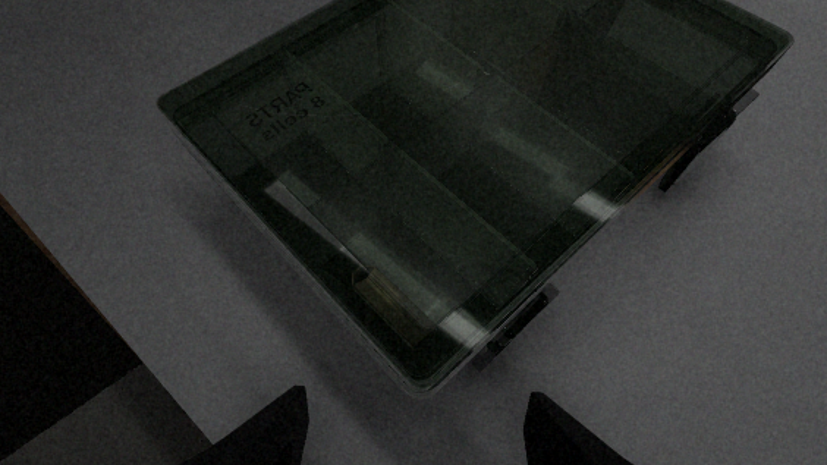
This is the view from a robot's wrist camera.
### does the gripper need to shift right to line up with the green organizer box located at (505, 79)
yes

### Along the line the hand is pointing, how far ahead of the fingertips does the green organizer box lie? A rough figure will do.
about 0.08 metres

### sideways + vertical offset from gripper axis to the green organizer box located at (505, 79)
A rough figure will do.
right 0.03 metres / up 0.08 metres

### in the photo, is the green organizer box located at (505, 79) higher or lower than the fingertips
higher

